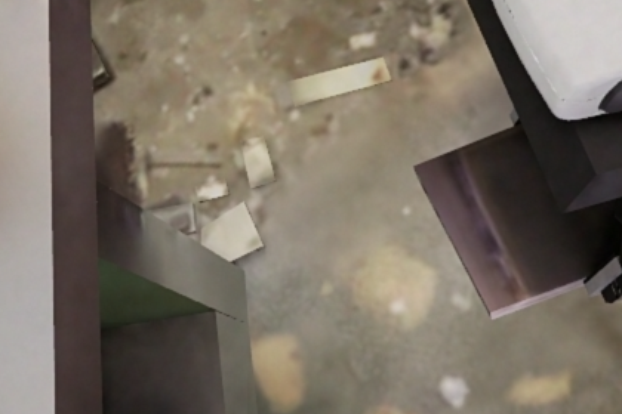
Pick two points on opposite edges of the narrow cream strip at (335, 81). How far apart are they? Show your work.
True span ≈ 13.3 cm
Endpoints: (290, 94), (387, 68)
Span in pixels = sqrt((387 - 290)^2 + (94 - 68)^2) = 100 px
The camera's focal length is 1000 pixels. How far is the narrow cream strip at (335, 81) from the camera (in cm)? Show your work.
Depth = focal length * true span / span in pixels = 1000 * 13.3 / 100 = 133.0 cm
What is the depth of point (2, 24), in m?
0.447
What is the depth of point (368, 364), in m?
1.208
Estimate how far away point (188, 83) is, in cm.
136.2
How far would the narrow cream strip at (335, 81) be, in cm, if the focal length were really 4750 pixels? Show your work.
Depth = focal length * true span / span in pixels = 4750 * 13.3 / 100 = 631.8 cm
